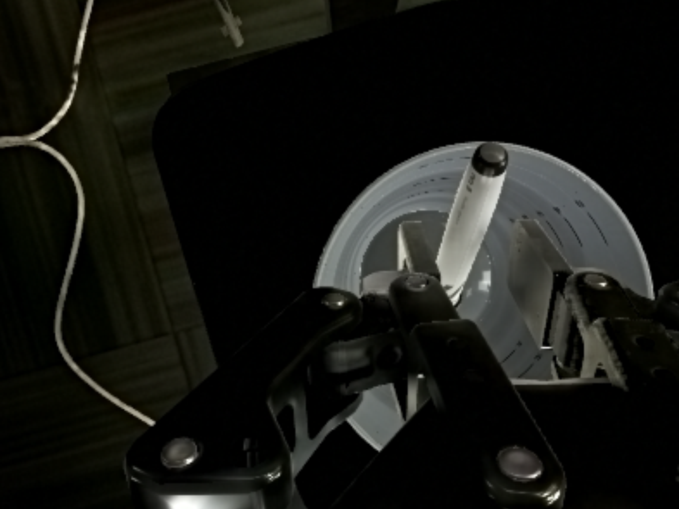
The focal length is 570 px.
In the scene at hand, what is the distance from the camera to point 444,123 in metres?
0.263

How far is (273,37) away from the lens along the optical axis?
0.948 meters

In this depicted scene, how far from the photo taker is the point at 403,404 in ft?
0.408

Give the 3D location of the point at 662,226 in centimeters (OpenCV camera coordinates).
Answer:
(15.1, -1.3, 26.3)

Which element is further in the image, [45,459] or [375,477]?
[45,459]

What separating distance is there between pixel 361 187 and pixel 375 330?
0.151 m

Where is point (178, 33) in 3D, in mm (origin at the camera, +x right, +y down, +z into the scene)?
(-262, -362, 951)

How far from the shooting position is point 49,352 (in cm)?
98.2

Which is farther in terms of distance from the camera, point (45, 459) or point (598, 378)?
point (45, 459)

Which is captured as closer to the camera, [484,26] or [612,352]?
[612,352]

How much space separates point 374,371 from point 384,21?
190mm

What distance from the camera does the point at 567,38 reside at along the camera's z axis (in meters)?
0.260

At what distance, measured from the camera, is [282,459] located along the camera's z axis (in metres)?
0.082

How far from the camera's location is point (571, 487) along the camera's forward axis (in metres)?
0.078

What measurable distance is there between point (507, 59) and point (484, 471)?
0.753 feet

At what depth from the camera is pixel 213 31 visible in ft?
3.116

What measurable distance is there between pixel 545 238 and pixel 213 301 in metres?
0.166

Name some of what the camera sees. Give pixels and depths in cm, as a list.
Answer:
- marker (488, 159): 13.9 cm
